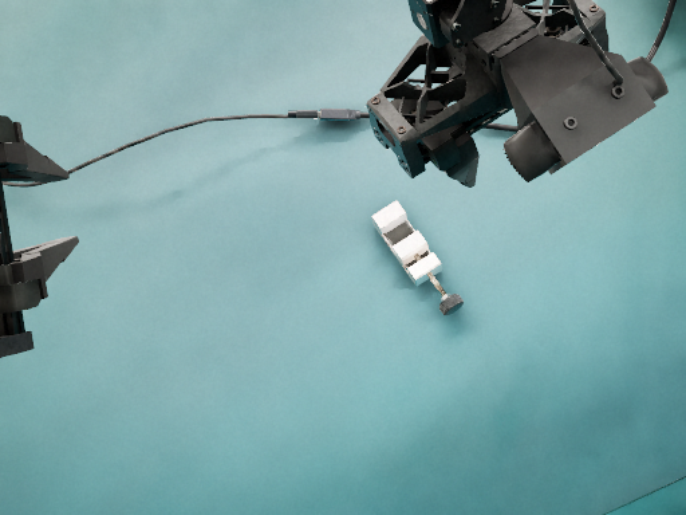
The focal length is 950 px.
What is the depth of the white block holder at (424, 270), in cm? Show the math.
Real span ≈ 10.3 cm
Edges: (382, 209), (454, 312)
Apparent span = √((454 - 382)² + (312 - 209)²) = 126 px
Distance = focal length · real span / apparent span = 950 · 10.3 / 126 = 77.7 cm
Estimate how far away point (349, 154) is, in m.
0.811
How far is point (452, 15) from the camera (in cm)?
50.3
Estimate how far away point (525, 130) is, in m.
0.481
